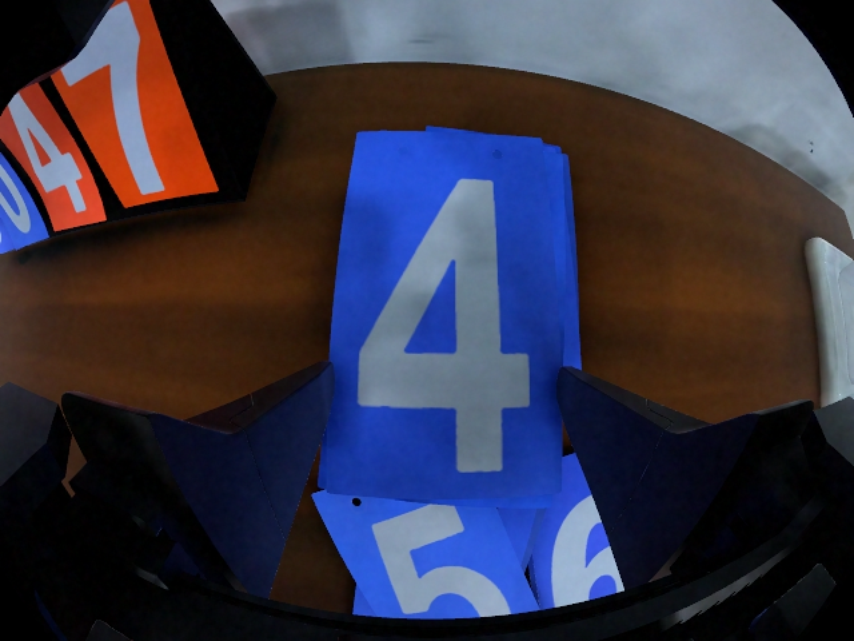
**Lateral offset, tool tip to the blue card @ 424,282? Answer in a sentence.**
The arm's lateral step to align the jaws with the blue card @ 424,282 is 0.6 cm to the left.

**Forward distance along the gripper's pointing direction, fingertips to the blue card @ 424,282? Answer in a sentence.**
The axial distance from the jaws to the blue card @ 424,282 is 1.7 cm.

